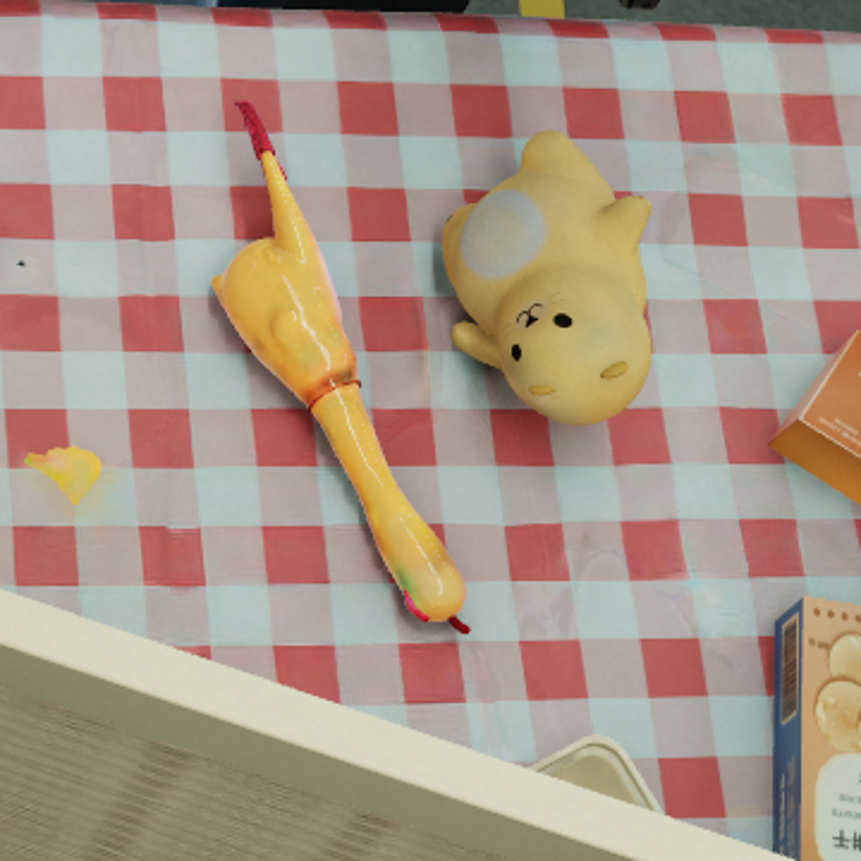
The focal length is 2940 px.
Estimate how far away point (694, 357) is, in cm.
195.6
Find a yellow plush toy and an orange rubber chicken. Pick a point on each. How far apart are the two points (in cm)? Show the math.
Yellow plush toy: pixel (558, 316), depth ≈ 179.4 cm
Orange rubber chicken: pixel (309, 355), depth ≈ 184.4 cm
Difference in the image plane ≈ 15.1 cm
Depth difference = 184.4 − 179.4 = 5.0 cm
Distance = √(difference in the image plane² + depth difference²) = √(15.1² + 5.0²) = 15.9 cm
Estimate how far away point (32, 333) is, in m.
1.876
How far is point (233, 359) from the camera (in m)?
1.894
